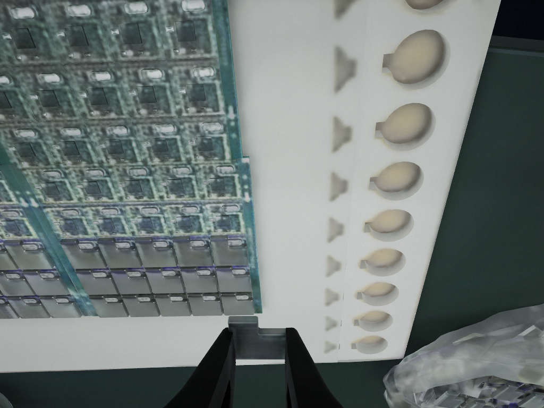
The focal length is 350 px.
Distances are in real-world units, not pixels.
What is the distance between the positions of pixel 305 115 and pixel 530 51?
3.76 inches

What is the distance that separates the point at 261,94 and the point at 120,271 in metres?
0.12

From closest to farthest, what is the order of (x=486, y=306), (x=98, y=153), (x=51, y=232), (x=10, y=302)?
(x=98, y=153) < (x=51, y=232) < (x=10, y=302) < (x=486, y=306)

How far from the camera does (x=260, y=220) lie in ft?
0.59

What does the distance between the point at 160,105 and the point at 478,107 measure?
13.8cm

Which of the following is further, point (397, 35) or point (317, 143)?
point (317, 143)

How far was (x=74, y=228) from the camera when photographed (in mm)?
179

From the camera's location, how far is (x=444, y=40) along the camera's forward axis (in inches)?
5.30

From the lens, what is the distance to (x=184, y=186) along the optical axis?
0.16 m

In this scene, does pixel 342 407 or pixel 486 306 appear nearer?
pixel 342 407

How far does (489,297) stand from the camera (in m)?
0.24

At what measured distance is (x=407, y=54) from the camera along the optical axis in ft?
0.46

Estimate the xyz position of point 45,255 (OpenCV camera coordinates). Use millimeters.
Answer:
(-121, 28, 189)

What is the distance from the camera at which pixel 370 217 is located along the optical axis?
0.18 m

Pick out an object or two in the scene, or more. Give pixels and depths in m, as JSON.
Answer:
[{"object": "green panel", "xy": [150, 211], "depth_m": 0.171}, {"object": "white tray", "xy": [389, 195], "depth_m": 0.178}]

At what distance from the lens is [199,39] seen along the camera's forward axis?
0.13m

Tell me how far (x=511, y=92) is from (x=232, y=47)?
0.400 feet

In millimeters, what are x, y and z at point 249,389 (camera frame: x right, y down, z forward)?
(-20, 164, 314)
